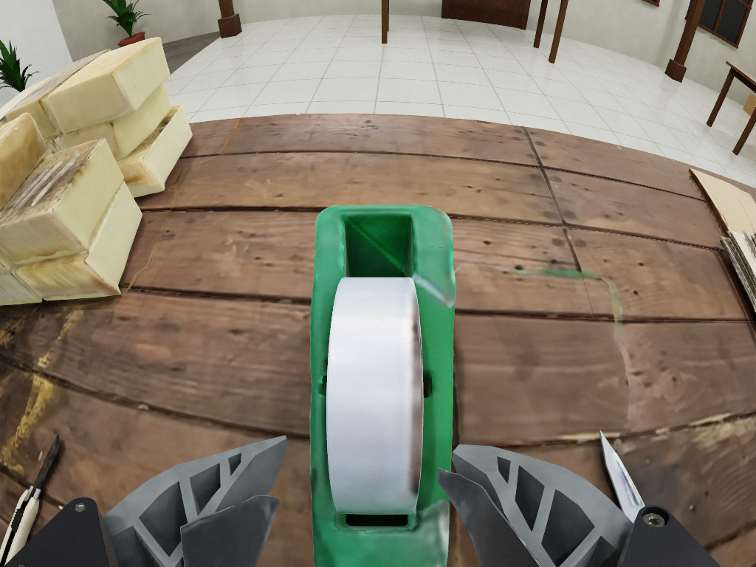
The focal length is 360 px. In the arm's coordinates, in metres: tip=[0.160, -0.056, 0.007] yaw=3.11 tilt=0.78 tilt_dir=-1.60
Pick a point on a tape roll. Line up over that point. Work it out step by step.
Tape roll: pixel (368, 308)
Spot straight below the gripper: (367, 467)
Gap right in the image ≈ 0.001 m
Gap up in the image ≈ 0.046 m
Image right, in the arm's axes = (cos(yaw), sin(yaw)) = (cos(3.11), sin(3.11)) = (-1.000, 0.032)
Image up, in the arm's axes = (-sin(yaw), cos(yaw)) = (-0.032, -1.000)
Move = gap right × image right + gap up × image up = 0.001 × (-1.000, 0.032) + 0.046 × (-0.032, -1.000) = (-0.002, -0.046) m
New position = tip + move = (0.160, -0.056) + (-0.002, -0.046) = (0.158, -0.102) m
Distance to move = √((-0.002)² + (-0.046)²) = 0.046 m
Lined up already (within 0.02 m)? 0.046 ≥ 0.02, so no
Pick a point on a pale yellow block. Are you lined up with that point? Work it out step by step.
Pale yellow block: pixel (156, 154)
Spot straight below the gripper: (367, 467)
Gap right in the image ≈ -0.233 m
Gap up in the image ≈ 0.286 m
Image right, in the arm's axes = (cos(yaw), sin(yaw)) = (cos(3.11), sin(3.11)) = (-1.000, 0.032)
Image up, in the arm's axes = (-sin(yaw), cos(yaw)) = (-0.032, -1.000)
Move = gap right × image right + gap up × image up = -0.233 × (-1.000, 0.032) + 0.286 × (-0.032, -1.000) = (0.224, -0.293) m
New position = tip + move = (0.160, -0.056) + (0.224, -0.293) = (0.384, -0.349) m
Distance to move = √(0.224² + (-0.293)²) = 0.369 m
Lined up (within 0.02 m)? 0.369 ≥ 0.02, so no
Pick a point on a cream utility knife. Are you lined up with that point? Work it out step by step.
Cream utility knife: pixel (29, 498)
Spot straight below the gripper: (367, 467)
Gap right in the image ≈ -0.249 m
Gap up in the image ≈ -0.057 m
Image right, in the arm's axes = (cos(yaw), sin(yaw)) = (cos(3.11), sin(3.11)) = (-1.000, 0.032)
Image up, in the arm's axes = (-sin(yaw), cos(yaw)) = (-0.032, -1.000)
Move = gap right × image right + gap up × image up = -0.249 × (-1.000, 0.032) + (-0.057) × (-0.032, -1.000) = (0.251, 0.049) m
New position = tip + move = (0.160, -0.056) + (0.251, 0.049) = (0.411, -0.007) m
Distance to move = √(0.251² + 0.049²) = 0.256 m
Lined up (within 0.02 m)? 0.256 ≥ 0.02, so no
